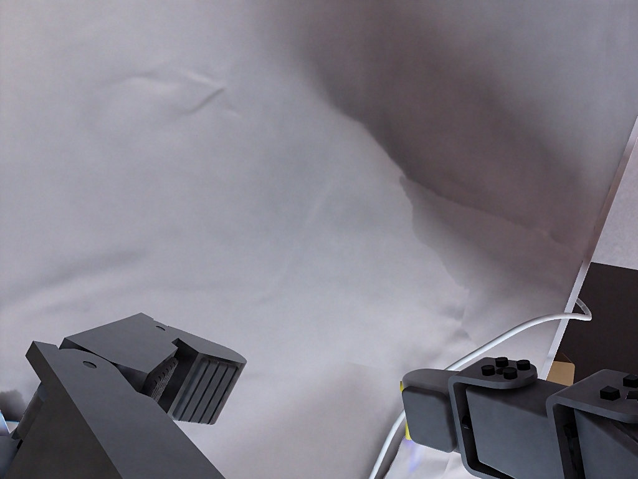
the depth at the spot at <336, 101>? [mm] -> 309 mm, roughly.
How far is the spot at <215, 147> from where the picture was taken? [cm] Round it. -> Estimated at 32 cm.
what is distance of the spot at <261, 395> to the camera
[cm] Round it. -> It's roughly 36 cm from the lens.
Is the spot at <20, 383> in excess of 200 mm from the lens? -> yes
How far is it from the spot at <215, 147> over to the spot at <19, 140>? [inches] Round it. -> Around 5 in.
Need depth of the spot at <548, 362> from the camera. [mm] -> The spot at <548, 362> sits about 350 mm away.
